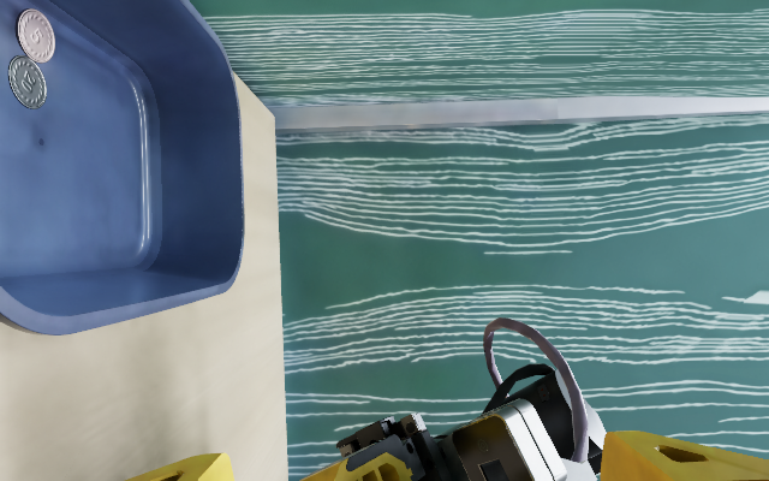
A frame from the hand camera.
### Q: how far are the fingertips from the coin at (27,31)? Measure in centimeters. No need to be exact.
26

### Q: how far are the fingertips from the spot at (543,386)? Measure in centimeters. No need to be exact.
26

### Q: how far are the fingertips from the spot at (103,275)? Measure in centimeters. No need to be exact.
24

### Q: how far are the fingertips from the spot at (109,73)? Measure in centimeters. No need to be exact.
31

